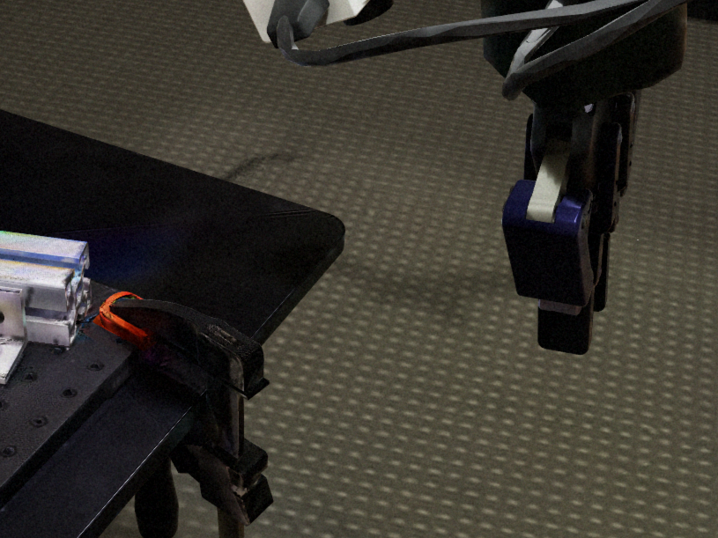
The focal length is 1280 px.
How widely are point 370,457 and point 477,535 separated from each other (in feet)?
0.622

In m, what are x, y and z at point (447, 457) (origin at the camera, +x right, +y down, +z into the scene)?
(0.120, 0.257, 1.747)

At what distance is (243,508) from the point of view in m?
0.740

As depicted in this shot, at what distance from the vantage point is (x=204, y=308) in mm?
775

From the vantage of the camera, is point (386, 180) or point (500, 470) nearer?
point (500, 470)

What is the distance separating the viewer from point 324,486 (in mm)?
1687

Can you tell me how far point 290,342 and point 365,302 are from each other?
0.157 m

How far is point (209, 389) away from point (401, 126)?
180.0 centimetres

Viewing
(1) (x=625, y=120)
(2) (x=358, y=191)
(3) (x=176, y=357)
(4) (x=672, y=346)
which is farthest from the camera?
(2) (x=358, y=191)

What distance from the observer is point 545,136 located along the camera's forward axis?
46.1 cm

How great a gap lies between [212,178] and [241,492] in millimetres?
249

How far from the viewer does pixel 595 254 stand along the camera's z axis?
500 millimetres

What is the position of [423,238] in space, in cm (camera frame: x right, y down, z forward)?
(10.9, -5.2, 216.9)

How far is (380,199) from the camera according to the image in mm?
2257

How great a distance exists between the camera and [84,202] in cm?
85.8

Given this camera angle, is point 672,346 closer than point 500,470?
No

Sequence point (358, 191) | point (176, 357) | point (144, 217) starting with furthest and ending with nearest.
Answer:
point (358, 191) → point (144, 217) → point (176, 357)

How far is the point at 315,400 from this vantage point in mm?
1822

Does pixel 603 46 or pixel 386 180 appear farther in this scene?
pixel 386 180

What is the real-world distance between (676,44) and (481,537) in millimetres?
1253

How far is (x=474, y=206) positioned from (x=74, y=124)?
762mm

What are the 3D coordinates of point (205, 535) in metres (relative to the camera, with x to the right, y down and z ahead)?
(-0.193, 0.335, 1.604)

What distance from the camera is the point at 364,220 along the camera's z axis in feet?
7.219
